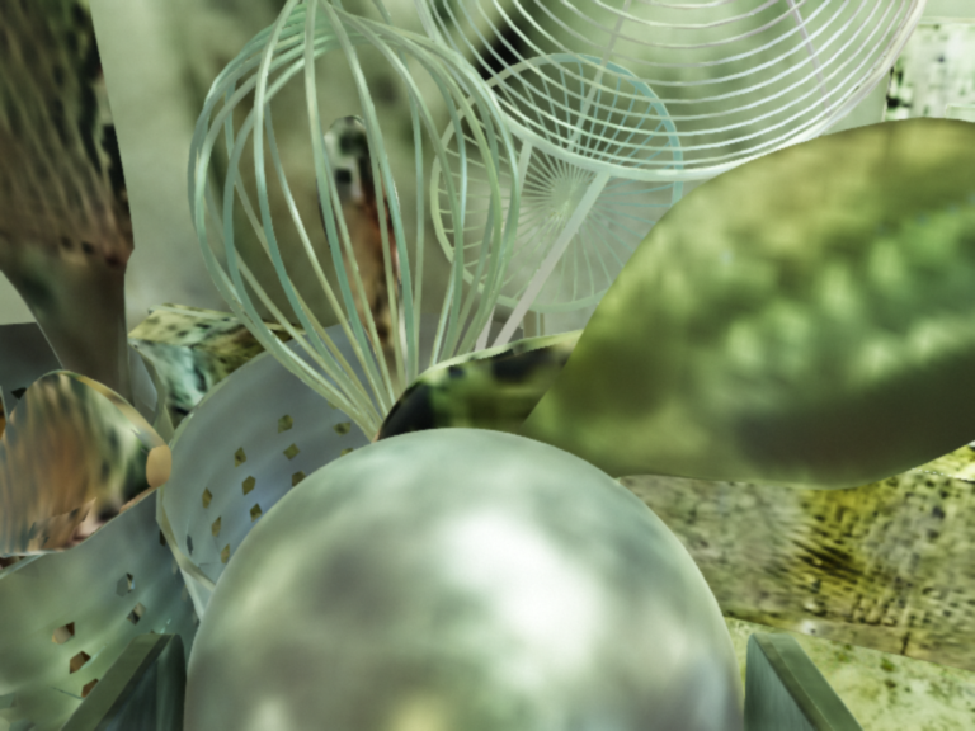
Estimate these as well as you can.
<question>How far should the end effector advance along its axis to be level with the round wire strainer @ [565, 199]?
(A) 1 inch (B) 3 inches (C) 6 inches</question>
<answer>C</answer>
<question>How far should the end effector advance along its axis to be level with the wire utensil @ [552, 255]?
(A) 4 inches (B) 3 inches</question>
<answer>A</answer>
<question>Gripper vs the whisk @ [329, 38] in the camera picture: move up or move down to point straight at it?
(A) down (B) up</question>
<answer>B</answer>
<question>Depth reading at the whisk @ [329, 38]?
(A) 8 inches (B) 3 inches (C) 5 inches (D) 2 inches</question>
<answer>A</answer>
<question>Aligning with the round wire strainer @ [565, 199]. Lateral correction? Vertical correction?
(A) 1 inch right, then 3 inches up (B) 1 inch left, then 3 inches up (C) 1 inch left, then 3 inches down (D) 1 inch right, then 3 inches down</question>
<answer>A</answer>
